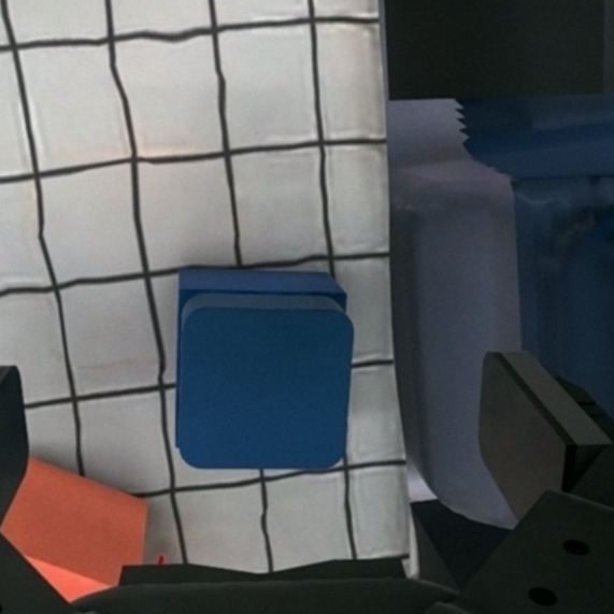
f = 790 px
Q1. is the small blue block at [267, 329] thinner than 13 cm across
A1. Yep.

